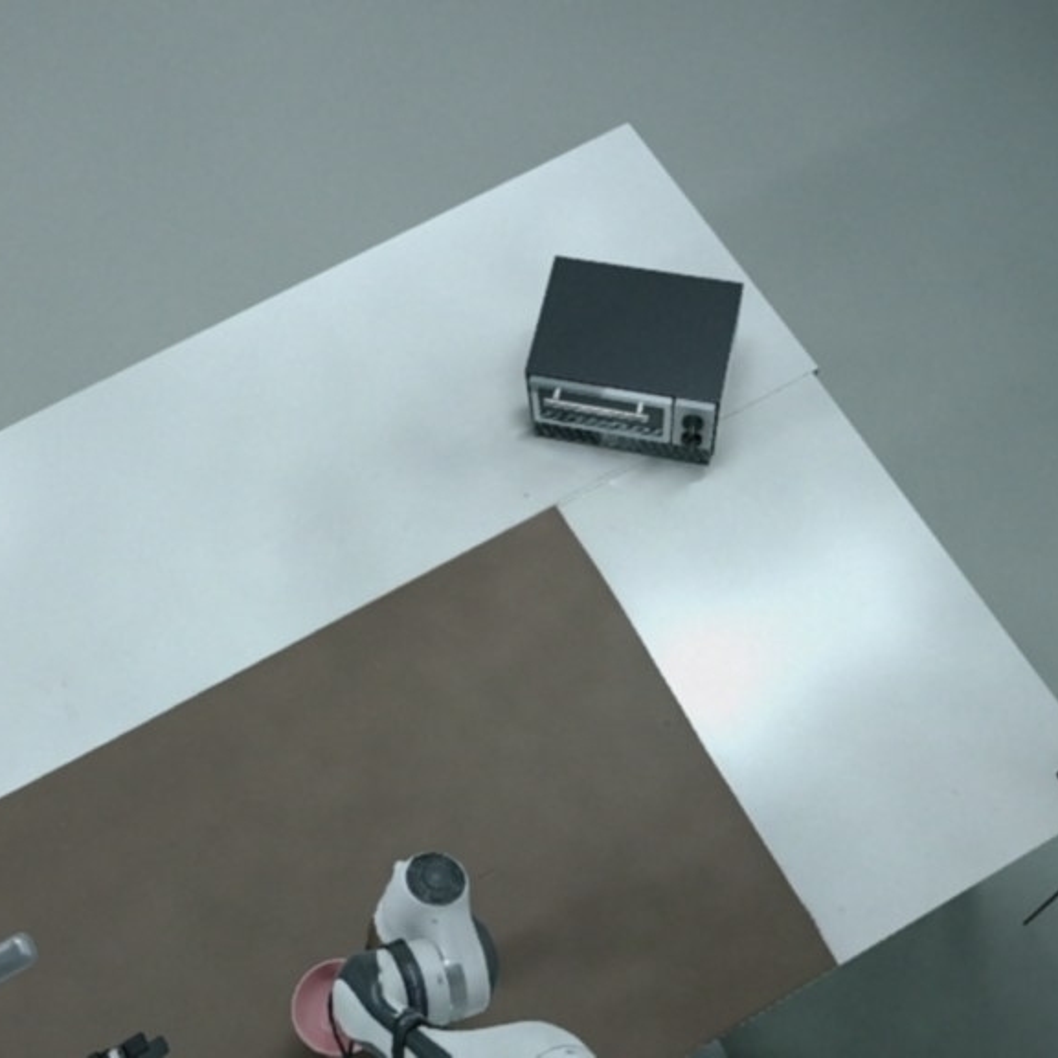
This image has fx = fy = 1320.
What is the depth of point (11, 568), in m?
2.119
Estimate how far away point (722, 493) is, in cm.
206.7
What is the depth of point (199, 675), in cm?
201.9
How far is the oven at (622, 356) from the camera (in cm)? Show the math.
Real size ≈ 29.6 cm
Edges: (532, 341), (728, 375)
Apparent size = √((728 − 532)² + (375 − 341)²) = 199 px
Depth = focal length × real size / apparent size = 1320 × 29.6 / 199 = 196.3 cm
